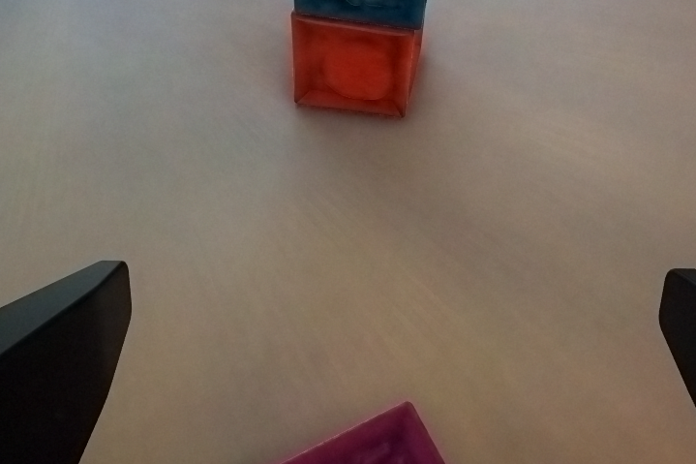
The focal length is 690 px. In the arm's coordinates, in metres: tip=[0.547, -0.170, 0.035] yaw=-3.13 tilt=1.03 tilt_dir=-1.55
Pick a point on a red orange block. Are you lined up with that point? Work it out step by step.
Red orange block: pixel (350, 79)
Where the gripper would land if lowered straight down: (372, 462)
Gap right in the picture: about -0.004 m
Gap up in the picture: about 0.175 m
Picture right, in the arm's axes = (cos(yaw), sin(yaw)) = (cos(-3.13), sin(-3.13)) = (-1.000, -0.012)
Picture up, in the arm's axes = (-sin(yaw), cos(yaw)) = (0.012, -1.000)
Move = gap right * picture right + gap up * picture up = -0.004 * (-1.000, -0.012) + 0.175 * (0.012, -1.000) = (0.006, -0.175) m
Goal = tip + move = (0.547, -0.170) + (0.006, -0.175) = (0.553, -0.345) m
Length of the move = sqrt(0.006^2 + (-0.175)^2) = 0.175 m
Lined up (within 0.02 m)? 0.175 >= 0.02, so no
